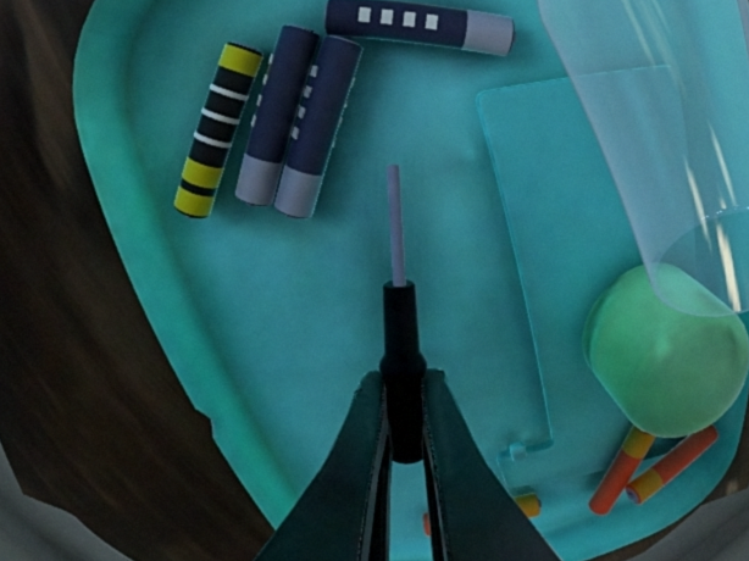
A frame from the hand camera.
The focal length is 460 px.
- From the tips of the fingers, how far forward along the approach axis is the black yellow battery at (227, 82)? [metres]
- about 0.035 metres
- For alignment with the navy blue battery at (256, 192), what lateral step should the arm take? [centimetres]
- left by 3.4 centimetres
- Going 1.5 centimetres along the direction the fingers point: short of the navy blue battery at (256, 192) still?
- yes
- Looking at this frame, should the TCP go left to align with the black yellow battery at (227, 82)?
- yes
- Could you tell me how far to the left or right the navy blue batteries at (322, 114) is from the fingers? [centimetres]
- left by 1.8 centimetres
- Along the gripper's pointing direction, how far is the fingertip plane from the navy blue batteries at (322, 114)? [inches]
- about 1.3 inches
